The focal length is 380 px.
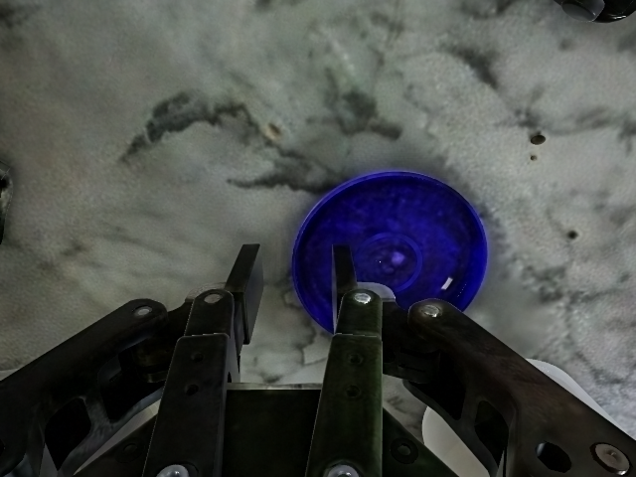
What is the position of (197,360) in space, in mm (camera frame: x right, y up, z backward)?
(-26, -27, -84)

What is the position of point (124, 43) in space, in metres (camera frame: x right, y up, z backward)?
(-0.071, 0.072, -0.142)

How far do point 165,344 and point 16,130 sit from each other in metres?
0.12

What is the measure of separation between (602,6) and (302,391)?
144mm

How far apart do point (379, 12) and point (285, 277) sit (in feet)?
0.38

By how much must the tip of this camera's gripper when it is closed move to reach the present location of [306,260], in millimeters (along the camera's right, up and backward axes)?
(4, 1, -17)

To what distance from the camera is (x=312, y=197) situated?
165 millimetres

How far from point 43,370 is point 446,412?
0.10 meters

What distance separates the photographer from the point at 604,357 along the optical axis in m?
0.20

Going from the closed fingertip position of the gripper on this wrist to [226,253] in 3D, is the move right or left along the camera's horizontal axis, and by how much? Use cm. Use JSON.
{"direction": "left", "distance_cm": 3.3}

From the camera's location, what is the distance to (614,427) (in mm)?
72

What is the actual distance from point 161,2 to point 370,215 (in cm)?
11.1

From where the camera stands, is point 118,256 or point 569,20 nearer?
point 569,20

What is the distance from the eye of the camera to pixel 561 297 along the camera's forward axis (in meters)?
0.19

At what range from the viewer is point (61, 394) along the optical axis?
8.5 centimetres

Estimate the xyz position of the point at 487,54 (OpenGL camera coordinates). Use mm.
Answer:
(63, 69, -144)

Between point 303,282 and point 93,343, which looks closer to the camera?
point 93,343

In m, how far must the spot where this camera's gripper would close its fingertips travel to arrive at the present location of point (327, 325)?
0.04

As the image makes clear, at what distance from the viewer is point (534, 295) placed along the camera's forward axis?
18.5 cm

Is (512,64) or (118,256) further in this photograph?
(118,256)

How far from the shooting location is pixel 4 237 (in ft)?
0.56

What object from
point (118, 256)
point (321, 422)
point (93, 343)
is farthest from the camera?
point (118, 256)

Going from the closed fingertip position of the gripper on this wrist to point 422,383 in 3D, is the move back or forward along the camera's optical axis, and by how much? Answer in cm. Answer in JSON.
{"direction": "back", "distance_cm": 4.8}

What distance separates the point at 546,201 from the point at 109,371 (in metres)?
0.17

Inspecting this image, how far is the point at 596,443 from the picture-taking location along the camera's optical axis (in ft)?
0.23

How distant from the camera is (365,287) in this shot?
127mm

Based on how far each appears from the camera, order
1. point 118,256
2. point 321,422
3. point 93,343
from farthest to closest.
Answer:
point 118,256 > point 93,343 > point 321,422
